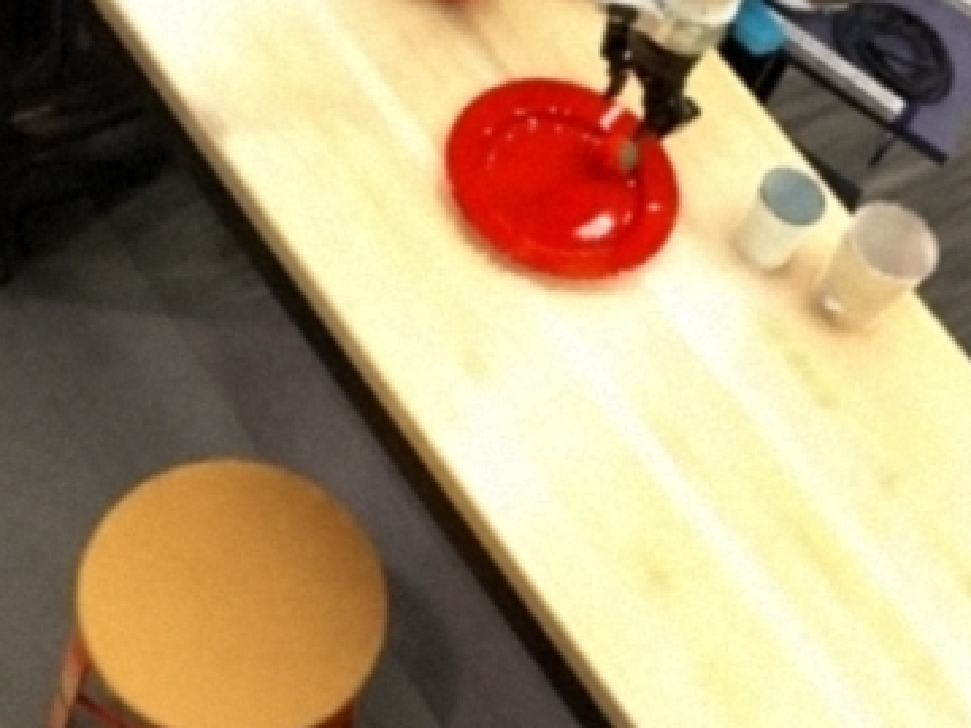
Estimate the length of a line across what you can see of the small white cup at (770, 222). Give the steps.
Real size: about 11.5 cm
Edge pixels: (741, 259), (808, 176)
Apparent size = sqrt((808 - 741)^2 + (259 - 176)^2) = 107 px
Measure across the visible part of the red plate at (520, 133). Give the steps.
Real size: about 25.9 cm
Edge pixels: (477, 94), (644, 262)
Apparent size = sqrt((644 - 477)^2 + (262 - 94)^2) = 237 px
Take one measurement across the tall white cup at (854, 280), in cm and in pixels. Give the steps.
Real size: about 14.9 cm
Edge pixels: (819, 316), (919, 216)
Apparent size = sqrt((919 - 819)^2 + (316 - 216)^2) = 141 px
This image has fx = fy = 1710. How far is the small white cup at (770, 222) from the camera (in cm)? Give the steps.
Distance = focal length * real size / apparent size = 1710 * 11.5 / 107 = 183.8 cm
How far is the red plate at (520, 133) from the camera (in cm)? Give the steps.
Distance = focal length * real size / apparent size = 1710 * 25.9 / 237 = 186.9 cm
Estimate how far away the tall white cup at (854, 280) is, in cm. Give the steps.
Distance = focal length * real size / apparent size = 1710 * 14.9 / 141 = 180.7 cm
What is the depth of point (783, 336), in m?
1.83
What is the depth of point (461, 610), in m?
2.69
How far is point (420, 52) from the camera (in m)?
1.87
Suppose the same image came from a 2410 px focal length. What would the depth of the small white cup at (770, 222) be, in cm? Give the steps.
Distance = focal length * real size / apparent size = 2410 * 11.5 / 107 = 259.0 cm
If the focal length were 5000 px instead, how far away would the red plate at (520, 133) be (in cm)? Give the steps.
Distance = focal length * real size / apparent size = 5000 * 25.9 / 237 = 546.4 cm
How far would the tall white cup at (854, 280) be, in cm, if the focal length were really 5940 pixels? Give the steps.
Distance = focal length * real size / apparent size = 5940 * 14.9 / 141 = 627.7 cm
